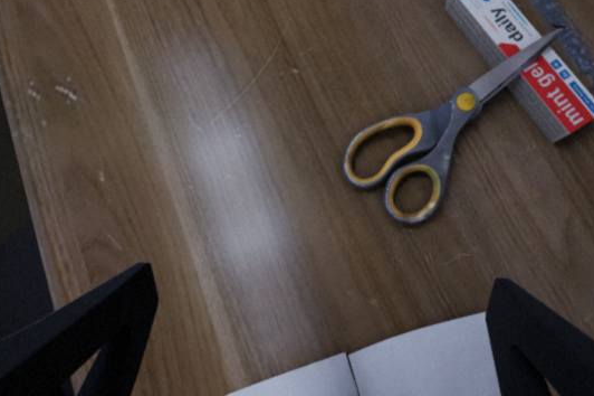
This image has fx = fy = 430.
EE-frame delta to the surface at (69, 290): Left 19.6 cm, then down 16.6 cm, then forward 15.2 cm.
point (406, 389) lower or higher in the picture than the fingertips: Lower.
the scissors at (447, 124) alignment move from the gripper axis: Right 9.0 cm, then down 5.7 cm.
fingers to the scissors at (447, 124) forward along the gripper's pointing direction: 23.2 cm.
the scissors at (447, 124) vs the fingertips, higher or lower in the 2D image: Higher.
